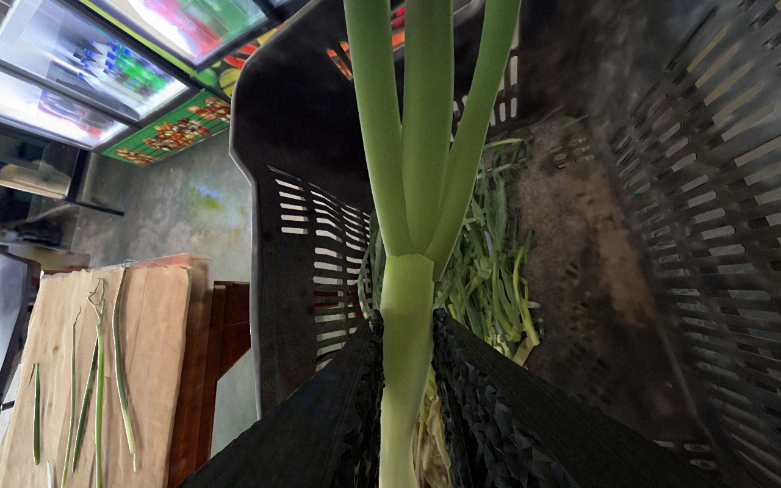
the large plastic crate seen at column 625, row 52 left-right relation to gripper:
Right.
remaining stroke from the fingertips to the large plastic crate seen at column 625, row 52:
9.6 inches.
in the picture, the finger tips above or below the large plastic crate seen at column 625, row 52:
Below.
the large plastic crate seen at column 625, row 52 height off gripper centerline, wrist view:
Up: 5.8 inches.
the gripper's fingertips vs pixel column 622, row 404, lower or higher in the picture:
Higher.
